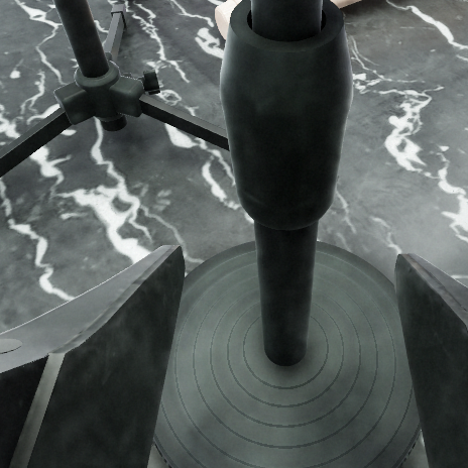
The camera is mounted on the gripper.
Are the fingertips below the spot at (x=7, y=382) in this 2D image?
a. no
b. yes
a
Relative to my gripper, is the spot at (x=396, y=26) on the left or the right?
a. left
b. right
b
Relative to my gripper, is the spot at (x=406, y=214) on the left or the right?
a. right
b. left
a
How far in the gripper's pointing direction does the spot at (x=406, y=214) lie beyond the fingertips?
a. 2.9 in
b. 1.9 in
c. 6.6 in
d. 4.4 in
a
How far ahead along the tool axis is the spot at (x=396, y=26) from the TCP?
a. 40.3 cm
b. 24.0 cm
b
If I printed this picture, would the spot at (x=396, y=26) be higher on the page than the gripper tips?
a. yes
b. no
a
